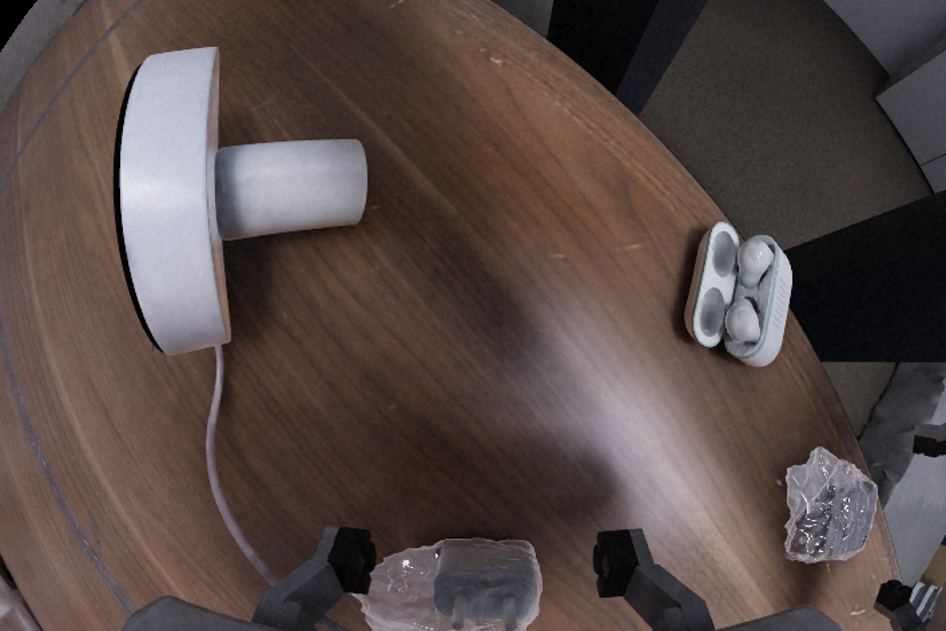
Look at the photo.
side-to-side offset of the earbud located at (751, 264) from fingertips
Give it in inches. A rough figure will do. For the earbud located at (751, 264): 5 inches right.
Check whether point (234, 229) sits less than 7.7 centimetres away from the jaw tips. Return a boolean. false
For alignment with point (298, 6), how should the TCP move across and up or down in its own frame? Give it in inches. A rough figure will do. The gripper should go 5 inches left and 10 inches up.
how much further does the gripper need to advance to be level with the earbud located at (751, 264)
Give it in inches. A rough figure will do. 3 inches along the approach axis.
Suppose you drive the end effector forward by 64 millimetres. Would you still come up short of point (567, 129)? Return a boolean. true
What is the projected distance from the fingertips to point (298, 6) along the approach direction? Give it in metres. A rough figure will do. Roughly 0.17 metres ahead of the tips.
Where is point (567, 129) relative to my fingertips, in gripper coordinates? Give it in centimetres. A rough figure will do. The TCP reaches point (567, 129) after a tool-frame translation of 4 centimetres right, 14 centimetres up and 12 centimetres forward.
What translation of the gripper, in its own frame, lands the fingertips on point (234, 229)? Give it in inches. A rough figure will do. In the end effector's own frame, reaching point (234, 229) takes a move of 4 inches left, 4 inches up and 2 inches forward.
